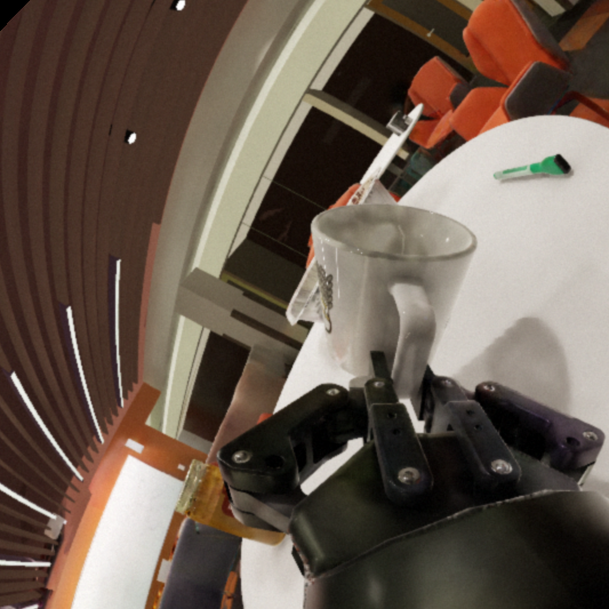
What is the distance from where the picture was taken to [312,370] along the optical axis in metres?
0.673

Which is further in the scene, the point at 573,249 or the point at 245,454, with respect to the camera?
the point at 573,249

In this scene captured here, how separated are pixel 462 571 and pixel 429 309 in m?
0.098

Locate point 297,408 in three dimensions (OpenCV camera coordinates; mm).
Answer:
(-3, 36, 106)

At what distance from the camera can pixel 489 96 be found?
1.150 metres

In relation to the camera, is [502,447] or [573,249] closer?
[502,447]

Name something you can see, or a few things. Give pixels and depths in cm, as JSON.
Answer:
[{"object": "orange chair", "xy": [521, 54], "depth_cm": 84.2}, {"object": "white mug", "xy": [374, 277], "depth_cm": 14.2}]

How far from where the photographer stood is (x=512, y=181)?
0.279 metres

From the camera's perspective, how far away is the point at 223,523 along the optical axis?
34.5 centimetres

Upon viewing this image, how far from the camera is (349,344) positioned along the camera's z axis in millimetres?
177

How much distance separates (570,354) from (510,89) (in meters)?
1.110

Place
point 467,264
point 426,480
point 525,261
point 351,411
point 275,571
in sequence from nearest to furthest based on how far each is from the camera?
point 426,480 → point 351,411 → point 467,264 → point 525,261 → point 275,571

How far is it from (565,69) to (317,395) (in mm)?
1481

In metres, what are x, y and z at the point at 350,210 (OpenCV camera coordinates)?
(0.029, -0.062, 0.203)

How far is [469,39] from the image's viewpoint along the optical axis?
1.028 metres

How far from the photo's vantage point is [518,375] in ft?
0.551

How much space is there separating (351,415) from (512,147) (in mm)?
393

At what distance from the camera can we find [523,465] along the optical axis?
6.7 centimetres
